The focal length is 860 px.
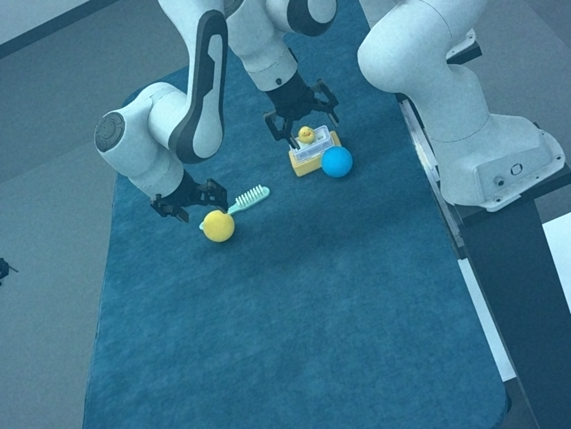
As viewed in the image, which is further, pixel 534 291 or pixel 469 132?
pixel 534 291

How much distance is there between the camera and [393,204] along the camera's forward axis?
5.372ft

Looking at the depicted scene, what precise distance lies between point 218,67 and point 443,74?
36.3cm

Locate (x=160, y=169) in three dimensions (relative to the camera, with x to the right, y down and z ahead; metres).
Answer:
(-0.221, -0.079, 1.515)

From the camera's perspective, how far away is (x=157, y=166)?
1.508 m

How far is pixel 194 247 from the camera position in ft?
5.916

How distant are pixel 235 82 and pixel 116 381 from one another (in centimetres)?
95.2

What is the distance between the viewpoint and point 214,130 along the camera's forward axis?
1438mm

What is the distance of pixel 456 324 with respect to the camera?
1.361 m

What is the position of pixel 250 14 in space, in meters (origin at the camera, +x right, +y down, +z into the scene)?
(-0.062, -0.355, 1.528)

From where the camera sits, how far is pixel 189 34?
4.521ft

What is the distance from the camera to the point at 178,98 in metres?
1.464

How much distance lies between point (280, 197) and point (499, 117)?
509 mm

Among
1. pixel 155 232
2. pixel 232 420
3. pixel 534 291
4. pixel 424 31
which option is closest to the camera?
pixel 424 31

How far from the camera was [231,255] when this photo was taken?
173.1 cm

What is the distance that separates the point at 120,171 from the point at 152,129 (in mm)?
95

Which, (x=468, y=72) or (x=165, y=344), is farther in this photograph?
(x=165, y=344)
